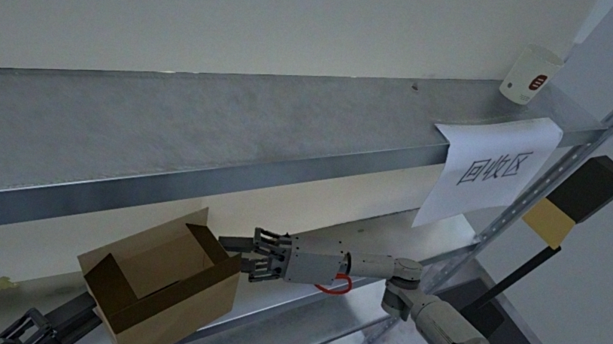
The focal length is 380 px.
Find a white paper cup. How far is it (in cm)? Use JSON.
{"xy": [523, 79], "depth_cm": 65.6}
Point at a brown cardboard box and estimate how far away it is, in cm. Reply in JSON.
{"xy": [178, 256], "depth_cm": 63.8}
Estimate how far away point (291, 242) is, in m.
0.652
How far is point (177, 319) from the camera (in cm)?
56.8
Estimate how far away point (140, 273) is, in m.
0.601
